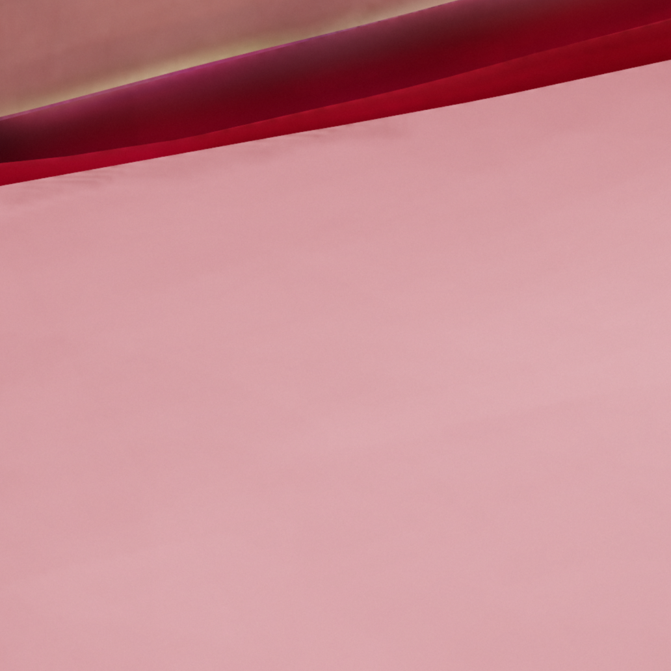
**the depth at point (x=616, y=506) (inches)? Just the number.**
18.4

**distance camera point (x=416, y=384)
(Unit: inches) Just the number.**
19.3

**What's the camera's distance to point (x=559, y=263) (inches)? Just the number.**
20.3

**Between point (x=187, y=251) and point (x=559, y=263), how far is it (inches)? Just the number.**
3.3

